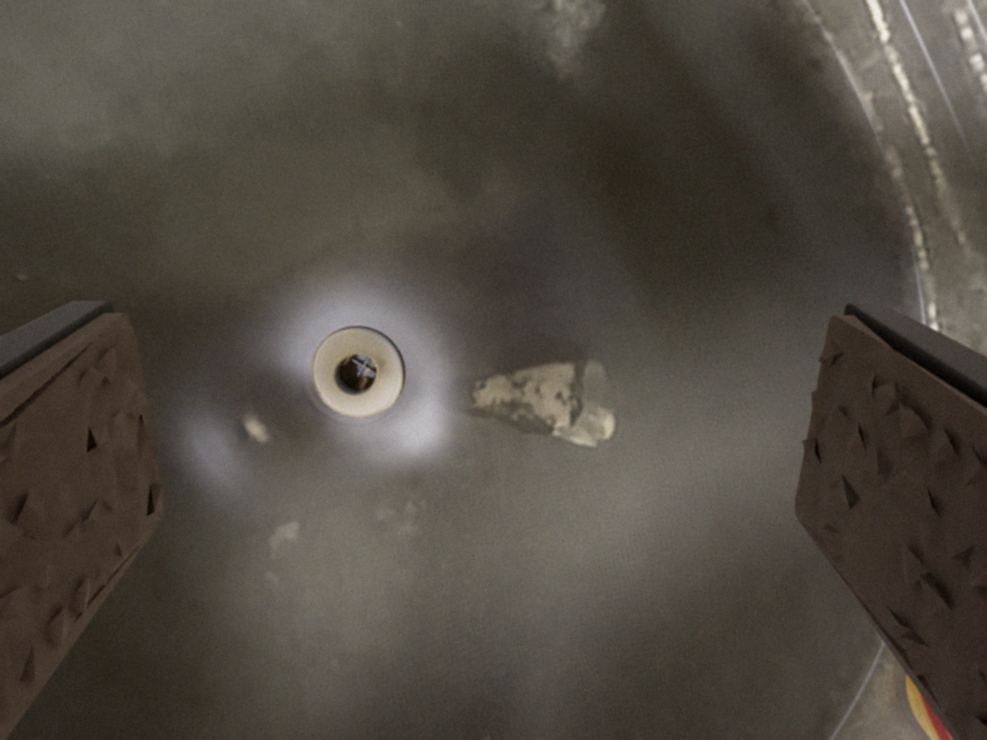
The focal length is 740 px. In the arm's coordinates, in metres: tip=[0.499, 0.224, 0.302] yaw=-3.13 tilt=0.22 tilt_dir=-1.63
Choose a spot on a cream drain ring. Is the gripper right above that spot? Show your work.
Cream drain ring: pixel (353, 378)
Going straight down, the gripper lands at: (470, 278)
Error right in the image ≈ -0.077 m
Error up in the image ≈ -0.065 m
Image right, in the arm's axes = (cos(yaw), sin(yaw)) = (cos(-3.13), sin(-3.13)) = (-1.000, -0.012)
Image up, in the arm's axes = (-sin(yaw), cos(yaw)) = (0.012, -1.000)
Move = error right · image right + error up · image up = -0.077 · (-1.000, -0.012) + (-0.065) · (0.012, -1.000) = (0.076, 0.066) m
New position = tip + move = (0.499, 0.224) + (0.076, 0.066) = (0.575, 0.290) m
Distance to move = √(0.076² + 0.066²) = 0.101 m
Lined up (within 0.02 m)? 0.101 ≥ 0.02, so no
